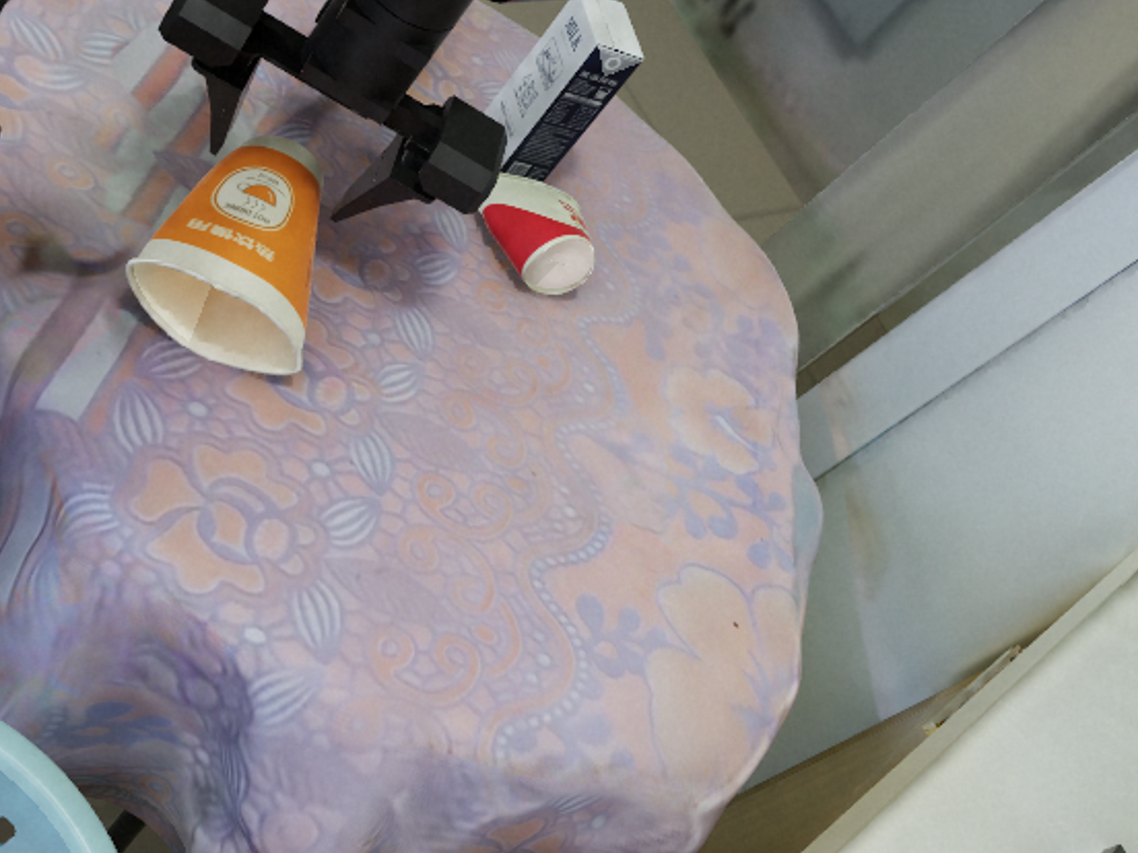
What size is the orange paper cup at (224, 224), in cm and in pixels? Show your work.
Actual size ≈ 11.8 cm
Edges: (209, 360), (233, 150)
Size in pixels = √((233 − 209)² + (360 − 150)²) = 211 px
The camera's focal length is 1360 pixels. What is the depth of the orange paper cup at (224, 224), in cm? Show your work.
Depth = focal length × actual size / size in pixels = 1360 × 11.8 / 211 = 76.1 cm
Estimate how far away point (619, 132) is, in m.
1.09
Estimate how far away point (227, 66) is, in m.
0.69
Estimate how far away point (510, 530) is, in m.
0.76
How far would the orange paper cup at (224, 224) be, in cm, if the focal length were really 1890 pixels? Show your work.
Depth = focal length × actual size / size in pixels = 1890 × 11.8 / 211 = 105.7 cm
